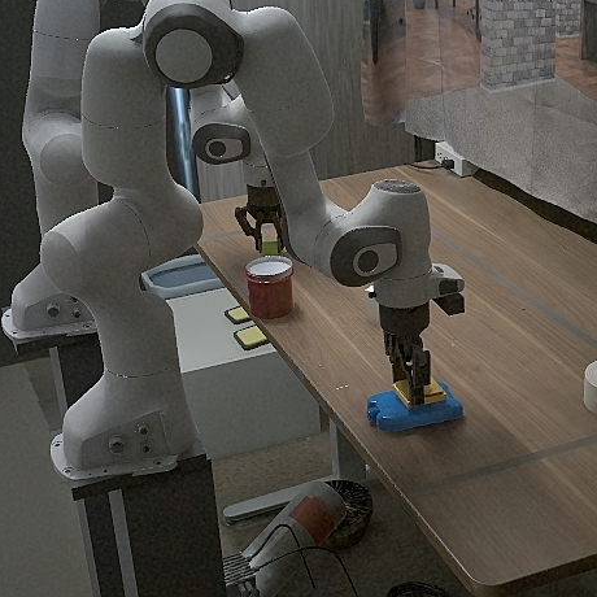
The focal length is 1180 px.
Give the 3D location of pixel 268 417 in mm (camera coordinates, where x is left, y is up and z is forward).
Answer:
(87, -337, 3356)

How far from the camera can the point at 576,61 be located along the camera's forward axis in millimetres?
2267

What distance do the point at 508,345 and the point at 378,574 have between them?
1.023 m

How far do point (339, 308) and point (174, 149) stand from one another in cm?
178.6

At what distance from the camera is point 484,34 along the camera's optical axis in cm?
256.7

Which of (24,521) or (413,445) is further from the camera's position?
(24,521)

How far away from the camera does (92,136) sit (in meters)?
1.529

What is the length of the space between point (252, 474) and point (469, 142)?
113.5 centimetres

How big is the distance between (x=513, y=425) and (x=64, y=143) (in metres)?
0.864

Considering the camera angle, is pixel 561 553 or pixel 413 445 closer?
pixel 561 553

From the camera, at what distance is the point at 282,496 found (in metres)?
3.115

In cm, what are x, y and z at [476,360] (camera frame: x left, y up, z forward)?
(-30.0, -10.4, 199.0)

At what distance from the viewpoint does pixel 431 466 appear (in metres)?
1.713

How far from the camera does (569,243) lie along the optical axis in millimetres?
2405

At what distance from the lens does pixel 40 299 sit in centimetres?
213.0

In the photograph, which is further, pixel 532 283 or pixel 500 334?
pixel 532 283

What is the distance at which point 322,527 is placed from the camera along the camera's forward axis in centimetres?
280.4
